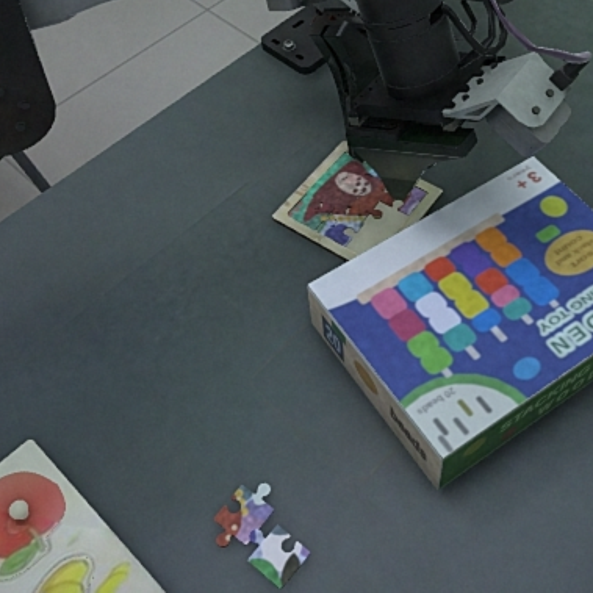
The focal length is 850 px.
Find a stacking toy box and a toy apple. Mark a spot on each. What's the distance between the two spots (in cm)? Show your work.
Stacking toy box: pixel (443, 288), depth ≈ 63.1 cm
Toy apple: pixel (21, 523), depth ≈ 57.8 cm
Gap in the image plane ≈ 33.0 cm
Depth gap = 63.1 − 57.8 = 5.3 cm
Total distance = √(gap in the image plane² + depth gap²) = √(33.0² + 5.3²) = 33.4 cm
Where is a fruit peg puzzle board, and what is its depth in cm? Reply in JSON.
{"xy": [113, 560], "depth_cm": 56.3}
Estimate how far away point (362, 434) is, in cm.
62.3
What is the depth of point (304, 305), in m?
0.69
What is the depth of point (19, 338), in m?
0.67
